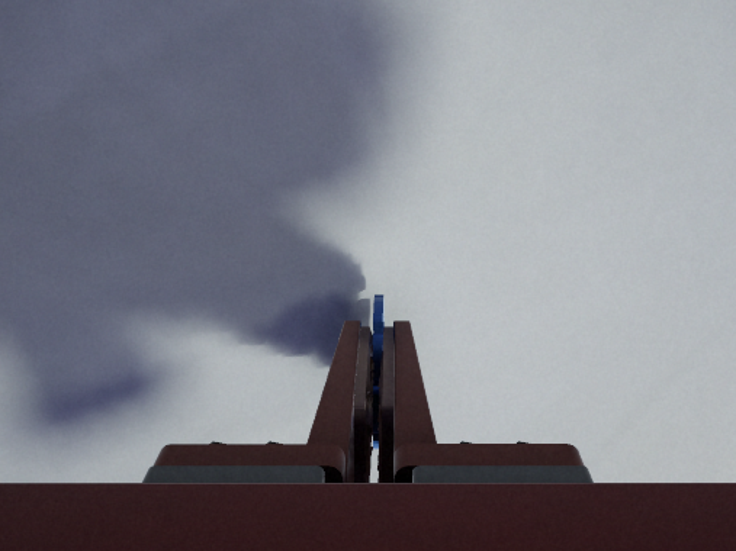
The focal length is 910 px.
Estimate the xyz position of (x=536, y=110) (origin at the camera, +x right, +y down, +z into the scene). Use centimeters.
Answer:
(3.8, -3.7, 20.4)

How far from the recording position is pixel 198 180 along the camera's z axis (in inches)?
6.96

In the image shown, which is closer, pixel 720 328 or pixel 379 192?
pixel 379 192

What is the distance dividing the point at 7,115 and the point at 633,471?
229 millimetres

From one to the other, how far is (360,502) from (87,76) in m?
0.092

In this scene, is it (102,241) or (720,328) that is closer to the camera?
(102,241)

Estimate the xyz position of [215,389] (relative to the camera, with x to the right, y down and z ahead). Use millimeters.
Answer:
(-34, 26, 206)

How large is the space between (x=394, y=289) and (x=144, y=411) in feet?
0.204

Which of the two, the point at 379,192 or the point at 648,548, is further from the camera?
the point at 379,192

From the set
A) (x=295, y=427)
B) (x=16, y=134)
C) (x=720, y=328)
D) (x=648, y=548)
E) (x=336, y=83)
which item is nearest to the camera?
(x=648, y=548)

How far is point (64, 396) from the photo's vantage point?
0.622ft

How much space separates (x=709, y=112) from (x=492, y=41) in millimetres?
72

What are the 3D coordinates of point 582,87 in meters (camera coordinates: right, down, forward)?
(0.049, -0.043, 0.206)

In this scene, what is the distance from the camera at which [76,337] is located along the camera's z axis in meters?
0.183

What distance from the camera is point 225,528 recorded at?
10.3 cm

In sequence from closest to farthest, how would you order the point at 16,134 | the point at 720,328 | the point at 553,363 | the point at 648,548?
the point at 648,548 → the point at 16,134 → the point at 553,363 → the point at 720,328

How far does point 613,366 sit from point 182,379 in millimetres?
131

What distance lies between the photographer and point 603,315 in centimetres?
25.2

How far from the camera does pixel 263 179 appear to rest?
0.599 feet

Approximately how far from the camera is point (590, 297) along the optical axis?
24.5 cm

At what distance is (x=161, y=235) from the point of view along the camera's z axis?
0.180 m

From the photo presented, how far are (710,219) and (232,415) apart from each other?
14.1cm

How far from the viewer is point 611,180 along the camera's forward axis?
226mm
